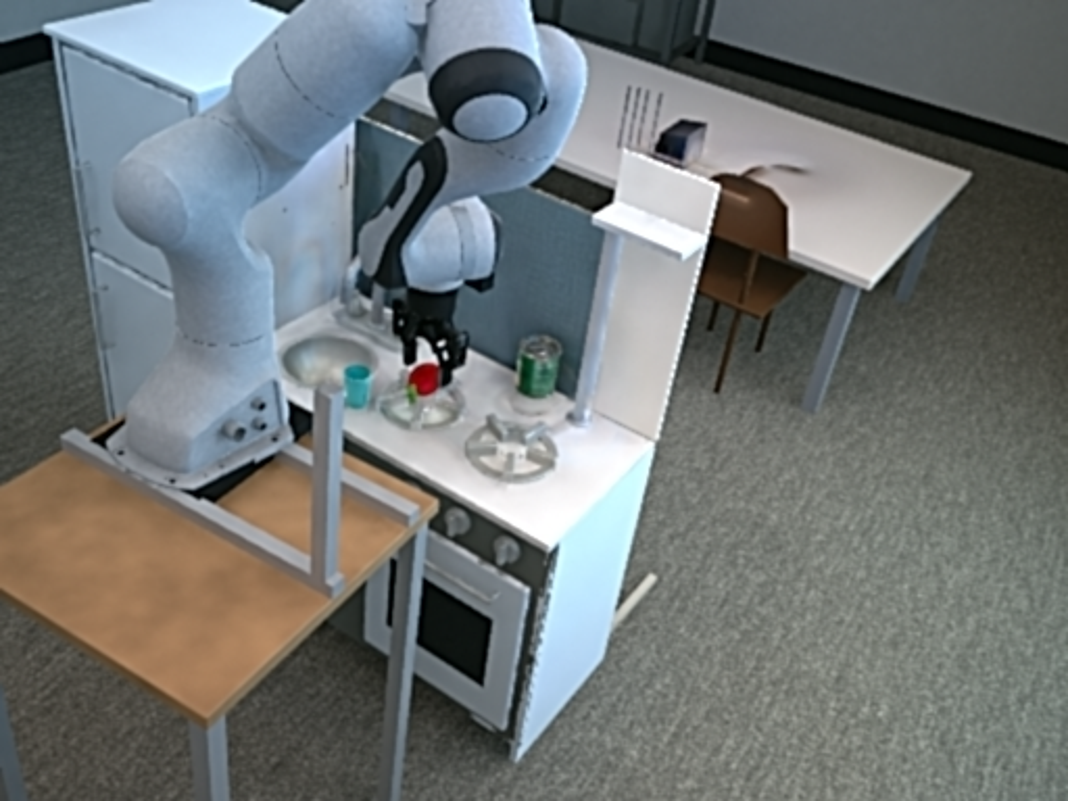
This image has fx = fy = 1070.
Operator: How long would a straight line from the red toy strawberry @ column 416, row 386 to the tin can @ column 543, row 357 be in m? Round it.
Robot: 0.2
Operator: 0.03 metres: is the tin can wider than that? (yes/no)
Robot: Yes.
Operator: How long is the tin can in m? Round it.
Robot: 0.1
